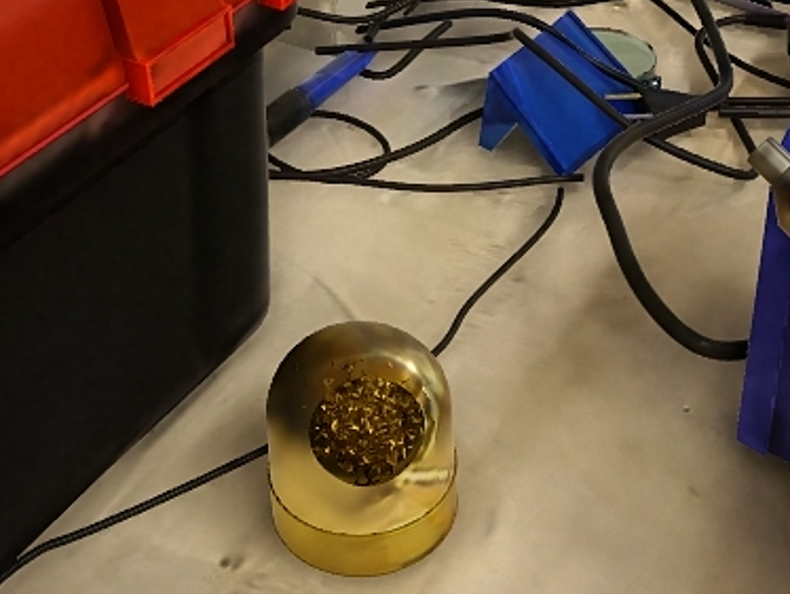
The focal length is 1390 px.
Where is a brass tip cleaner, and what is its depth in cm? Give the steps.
Location: (368, 402)
Opposite edges: (362, 321), (362, 577)
Size in pixels = 577 − 321 = 256 px
Physical size ≈ 8.6 cm
Depth = focal length × physical size ÷ size in pixels = 1390 × 8.6 ÷ 256 = 46.7 cm
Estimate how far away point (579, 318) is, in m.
0.58
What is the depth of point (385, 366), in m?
0.45
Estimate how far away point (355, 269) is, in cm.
61.3
